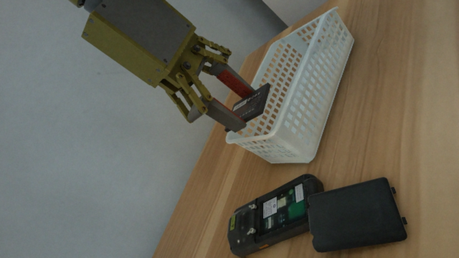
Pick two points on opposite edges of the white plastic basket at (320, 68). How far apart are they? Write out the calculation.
Real size ≈ 26.3 cm
Opposite edges: (264, 159), (333, 7)
Apparent size = √((333 - 264)² + (159 - 7)²) = 167 px
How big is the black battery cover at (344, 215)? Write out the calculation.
Real size ≈ 8.5 cm
Opposite edges: (309, 221), (397, 208)
Apparent size = √((397 - 309)² + (221 - 208)²) = 89 px
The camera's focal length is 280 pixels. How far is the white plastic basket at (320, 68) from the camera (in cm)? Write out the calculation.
Distance from the camera = focal length × real size / apparent size = 280 × 26.3 / 167 = 44.1 cm
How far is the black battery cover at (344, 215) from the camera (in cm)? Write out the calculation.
Distance from the camera = focal length × real size / apparent size = 280 × 8.5 / 89 = 26.7 cm
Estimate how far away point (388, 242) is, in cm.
25.1
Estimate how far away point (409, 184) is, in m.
0.270
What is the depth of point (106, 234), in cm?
57.8
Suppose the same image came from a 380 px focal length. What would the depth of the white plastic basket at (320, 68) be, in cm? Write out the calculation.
Distance from the camera = focal length × real size / apparent size = 380 × 26.3 / 167 = 59.8 cm
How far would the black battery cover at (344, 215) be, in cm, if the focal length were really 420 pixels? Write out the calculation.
Distance from the camera = focal length × real size / apparent size = 420 × 8.5 / 89 = 40.1 cm
